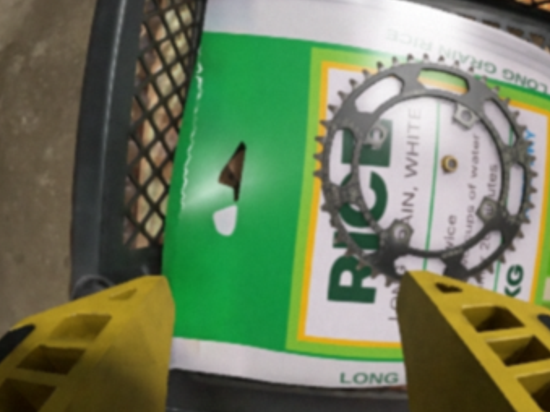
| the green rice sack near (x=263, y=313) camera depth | 26.4 centimetres |
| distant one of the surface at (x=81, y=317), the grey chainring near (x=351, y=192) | the grey chainring near (x=351, y=192) |
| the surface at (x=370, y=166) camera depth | 26.7 centimetres |
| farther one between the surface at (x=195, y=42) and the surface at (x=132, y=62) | the surface at (x=195, y=42) |
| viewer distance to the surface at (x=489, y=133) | 26.1 centimetres |
